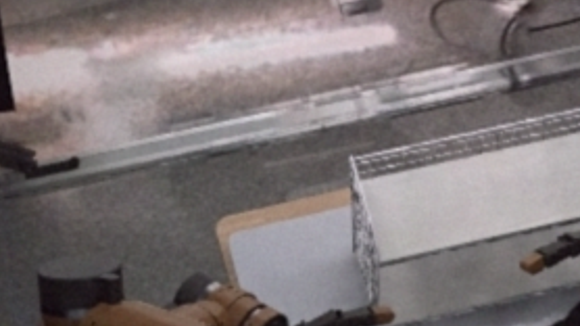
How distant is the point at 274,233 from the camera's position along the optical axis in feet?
9.096

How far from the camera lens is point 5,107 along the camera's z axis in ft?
11.617

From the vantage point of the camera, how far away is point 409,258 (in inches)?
98.70

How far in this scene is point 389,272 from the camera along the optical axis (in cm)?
270.6

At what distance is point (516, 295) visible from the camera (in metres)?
2.675

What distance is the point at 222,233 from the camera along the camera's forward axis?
9.177ft

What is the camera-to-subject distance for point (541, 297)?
8.816 ft
